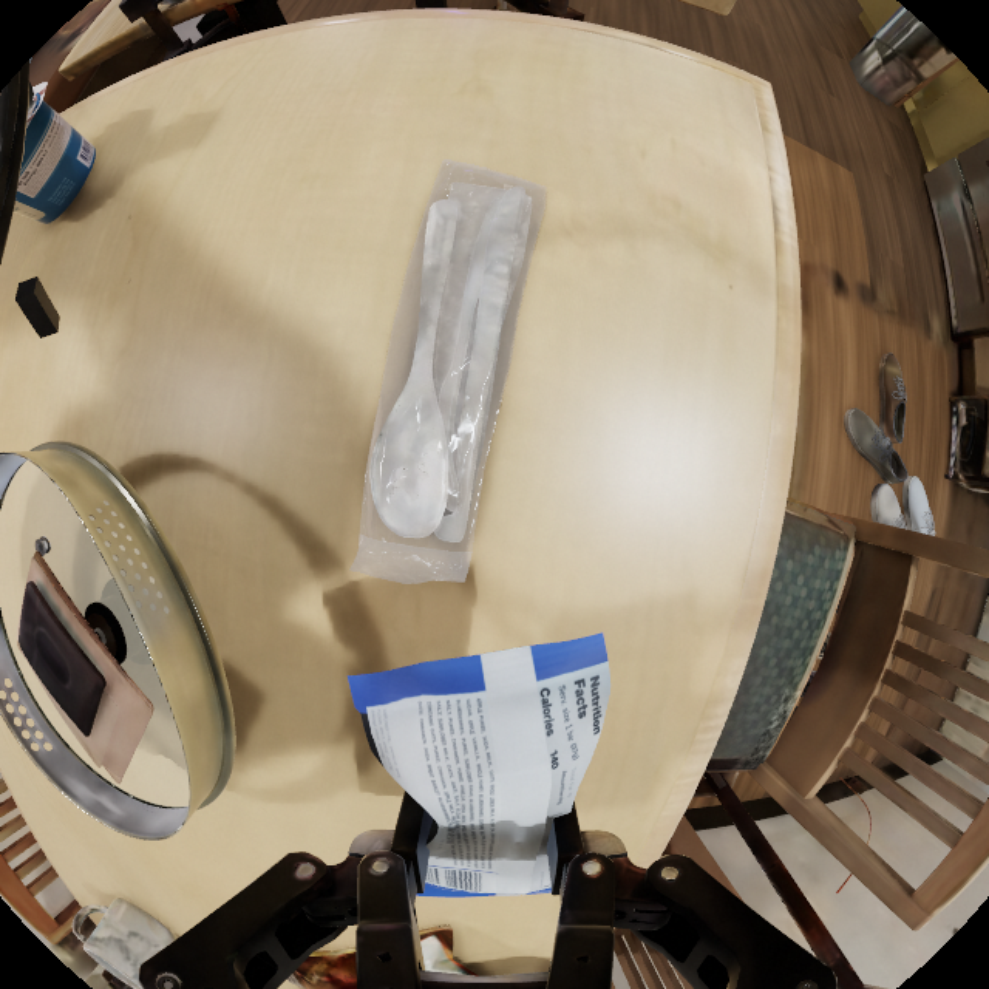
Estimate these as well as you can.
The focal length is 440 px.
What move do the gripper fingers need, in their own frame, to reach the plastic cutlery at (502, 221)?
Head 0.6 centimetres right, 21.5 centimetres up and 5.9 centimetres forward.
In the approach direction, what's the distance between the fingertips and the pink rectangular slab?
About 1.0 centimetres.
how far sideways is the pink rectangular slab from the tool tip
Estimate: 20.3 centimetres left.
